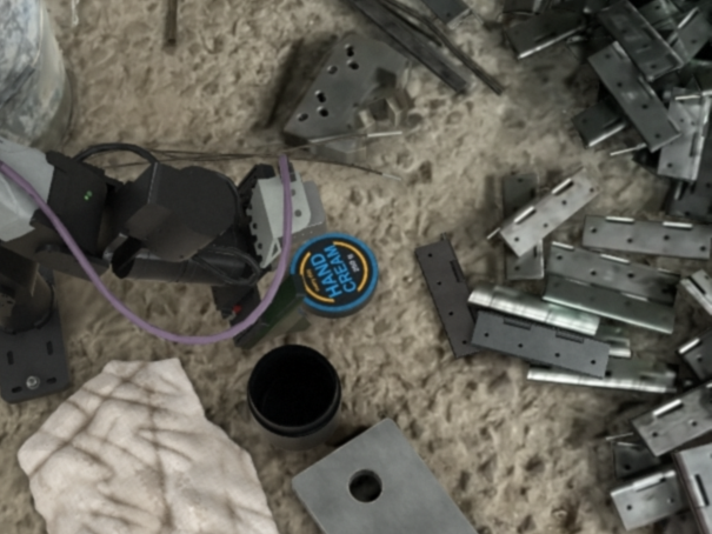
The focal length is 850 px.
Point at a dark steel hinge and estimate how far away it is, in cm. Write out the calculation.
Pixel: (450, 285)
Edges: (434, 302), (469, 289)
Apparent size = sqrt((469 - 434)^2 + (302 - 289)^2) = 37 px
True size: about 3.7 cm
Distance = focal length * true size / apparent size = 850 * 3.7 / 37 = 85.0 cm
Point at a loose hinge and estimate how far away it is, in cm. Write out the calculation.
Pixel: (589, 273)
Edges: (548, 258), (676, 290)
Apparent size = sqrt((676 - 548)^2 + (290 - 258)^2) = 132 px
True size: about 12.1 cm
Distance = focal length * true size / apparent size = 850 * 12.1 / 132 = 77.9 cm
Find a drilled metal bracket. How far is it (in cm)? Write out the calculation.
Pixel: (364, 62)
Edges: (297, 95), (410, 74)
Apparent size = sqrt((410 - 297)^2 + (95 - 74)^2) = 115 px
True size: about 12.6 cm
Distance = focal length * true size / apparent size = 850 * 12.6 / 115 = 93.1 cm
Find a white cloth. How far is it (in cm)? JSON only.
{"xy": [132, 448], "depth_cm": 78.0}
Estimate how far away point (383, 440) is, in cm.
76.6
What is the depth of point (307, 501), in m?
0.752
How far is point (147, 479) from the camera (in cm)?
76.9
